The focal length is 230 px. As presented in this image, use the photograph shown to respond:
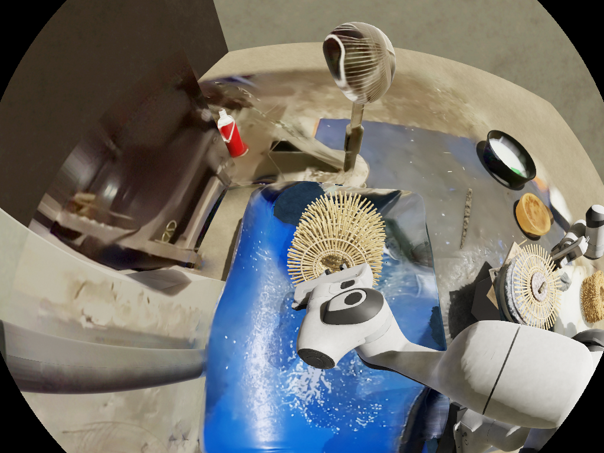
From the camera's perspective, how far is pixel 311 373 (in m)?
0.532

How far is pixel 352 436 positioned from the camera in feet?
1.309

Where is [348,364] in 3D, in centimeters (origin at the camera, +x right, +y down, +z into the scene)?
(12.8, 38.3, 53.4)

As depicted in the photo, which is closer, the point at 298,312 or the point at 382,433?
the point at 382,433

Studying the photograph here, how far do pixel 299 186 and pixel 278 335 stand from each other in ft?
1.496

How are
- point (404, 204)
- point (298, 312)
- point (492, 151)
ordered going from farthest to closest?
1. point (492, 151)
2. point (404, 204)
3. point (298, 312)

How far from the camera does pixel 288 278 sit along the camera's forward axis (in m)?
0.686

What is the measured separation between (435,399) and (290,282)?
0.526 meters

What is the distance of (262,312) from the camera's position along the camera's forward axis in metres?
0.588

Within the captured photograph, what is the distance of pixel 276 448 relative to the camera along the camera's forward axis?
1.220 feet

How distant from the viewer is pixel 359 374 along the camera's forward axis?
0.509 m

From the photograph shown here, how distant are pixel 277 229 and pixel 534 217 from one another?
1192 mm

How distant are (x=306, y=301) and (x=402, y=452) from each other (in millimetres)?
472

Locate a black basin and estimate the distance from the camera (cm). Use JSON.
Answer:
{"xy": [505, 156], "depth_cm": 86.9}

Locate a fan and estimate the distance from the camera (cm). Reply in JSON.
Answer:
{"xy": [372, 54], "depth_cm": 30.9}

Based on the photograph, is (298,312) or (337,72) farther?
(298,312)

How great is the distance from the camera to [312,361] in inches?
13.44

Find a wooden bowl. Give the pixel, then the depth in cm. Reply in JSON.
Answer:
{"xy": [541, 223], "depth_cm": 63.9}

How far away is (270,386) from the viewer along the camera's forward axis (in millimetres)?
486

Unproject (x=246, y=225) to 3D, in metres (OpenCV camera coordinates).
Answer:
(-0.160, -0.004, 0.639)
